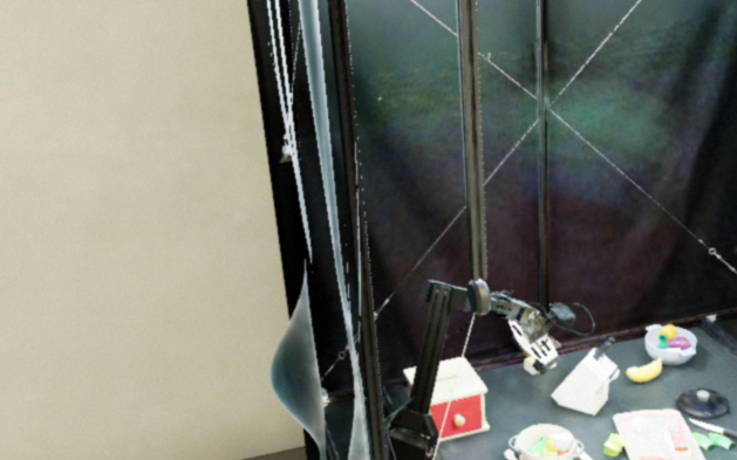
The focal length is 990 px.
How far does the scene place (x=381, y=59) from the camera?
210.2cm

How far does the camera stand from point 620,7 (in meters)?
2.19

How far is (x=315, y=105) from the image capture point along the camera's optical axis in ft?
4.41

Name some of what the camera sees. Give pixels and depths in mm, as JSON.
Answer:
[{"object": "toy pot", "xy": [668, 359], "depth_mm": 2364}, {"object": "yellow banana", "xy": [634, 376], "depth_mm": 2320}, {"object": "white round container", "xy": [544, 431], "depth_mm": 2067}, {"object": "black pot lid", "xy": [700, 402], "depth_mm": 2216}]

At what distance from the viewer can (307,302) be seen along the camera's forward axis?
6.605 feet

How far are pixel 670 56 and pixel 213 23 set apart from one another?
1.23m

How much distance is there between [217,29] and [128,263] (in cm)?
74.5

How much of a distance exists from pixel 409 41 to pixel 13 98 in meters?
1.20

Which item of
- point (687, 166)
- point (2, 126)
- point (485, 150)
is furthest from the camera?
point (2, 126)

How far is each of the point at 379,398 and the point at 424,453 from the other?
464 millimetres

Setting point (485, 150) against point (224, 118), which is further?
point (224, 118)

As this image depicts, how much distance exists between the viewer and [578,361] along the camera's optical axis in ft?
8.03

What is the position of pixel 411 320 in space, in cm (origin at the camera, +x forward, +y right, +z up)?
(236.3, 10.4, -21.6)

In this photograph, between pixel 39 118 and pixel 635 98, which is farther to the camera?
pixel 39 118

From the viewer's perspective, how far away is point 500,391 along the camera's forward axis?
2.35 metres

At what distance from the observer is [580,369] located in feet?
7.22

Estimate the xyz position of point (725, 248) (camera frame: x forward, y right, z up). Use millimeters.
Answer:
(2513, 909, -48)

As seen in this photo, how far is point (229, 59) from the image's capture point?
277.9 cm
